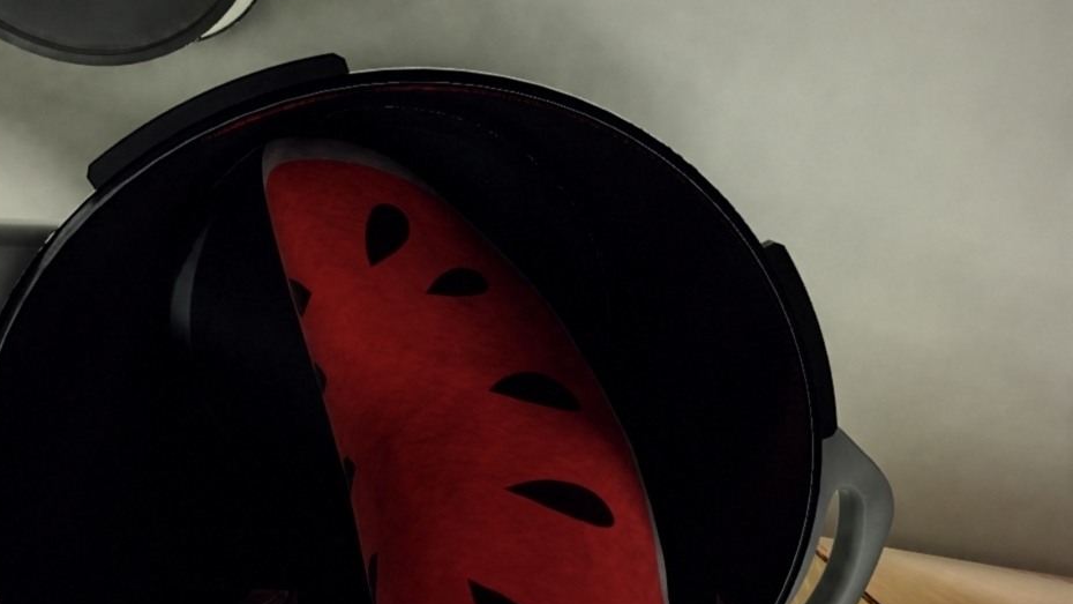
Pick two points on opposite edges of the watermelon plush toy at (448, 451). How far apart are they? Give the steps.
Physical span ≈ 4.7 cm
Edge pixels: (345, 474), (617, 416)
Apparent span = √((617 − 345)² + (474 − 416)²) = 278 px
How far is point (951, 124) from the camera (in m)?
0.202
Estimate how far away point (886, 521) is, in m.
0.123
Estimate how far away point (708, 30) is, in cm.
17.9
